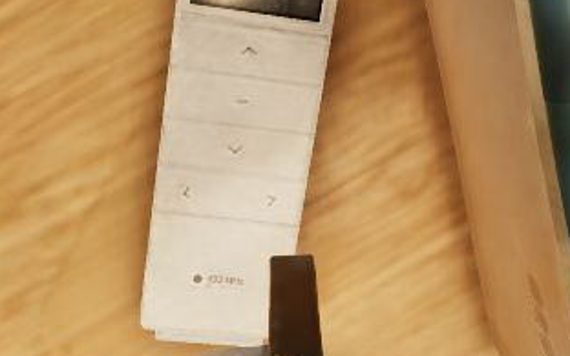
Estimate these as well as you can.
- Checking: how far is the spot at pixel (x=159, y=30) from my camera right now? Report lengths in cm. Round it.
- 29 cm
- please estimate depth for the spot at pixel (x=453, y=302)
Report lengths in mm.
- 327 mm
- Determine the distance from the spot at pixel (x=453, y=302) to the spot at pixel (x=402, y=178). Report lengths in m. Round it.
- 0.05 m
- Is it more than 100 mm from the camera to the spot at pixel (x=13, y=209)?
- yes
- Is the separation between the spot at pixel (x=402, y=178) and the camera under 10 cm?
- no
